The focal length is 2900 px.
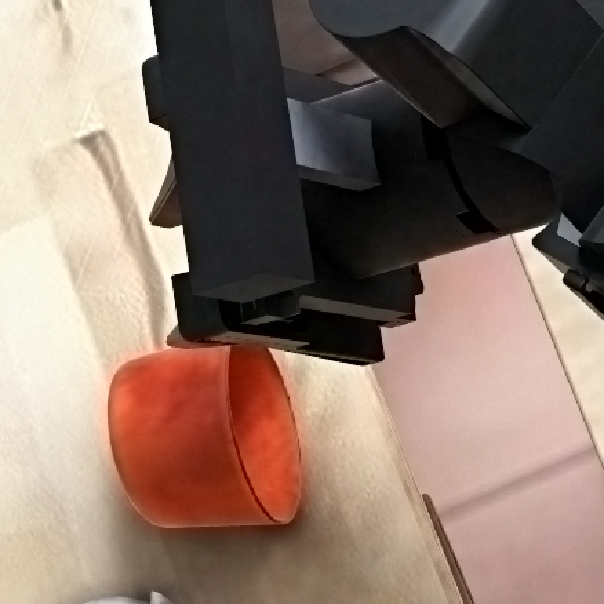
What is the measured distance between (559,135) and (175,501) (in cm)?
28.9

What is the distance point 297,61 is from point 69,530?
954 millimetres

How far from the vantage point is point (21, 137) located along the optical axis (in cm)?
113.8

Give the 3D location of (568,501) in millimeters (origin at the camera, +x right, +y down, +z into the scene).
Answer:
(182, 136, 1975)

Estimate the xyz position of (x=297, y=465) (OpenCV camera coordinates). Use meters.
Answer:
(-0.002, 0.061, 1.086)

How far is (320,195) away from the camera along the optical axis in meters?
0.876

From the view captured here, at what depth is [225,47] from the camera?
813 millimetres

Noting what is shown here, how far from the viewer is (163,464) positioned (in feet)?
3.390

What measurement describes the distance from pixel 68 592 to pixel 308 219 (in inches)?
10.61

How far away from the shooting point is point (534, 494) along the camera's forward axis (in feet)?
6.498

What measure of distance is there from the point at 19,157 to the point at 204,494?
17.8 cm

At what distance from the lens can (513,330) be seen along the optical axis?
6.586 feet

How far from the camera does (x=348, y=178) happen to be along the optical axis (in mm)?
852

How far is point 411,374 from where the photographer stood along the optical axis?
6.610 ft
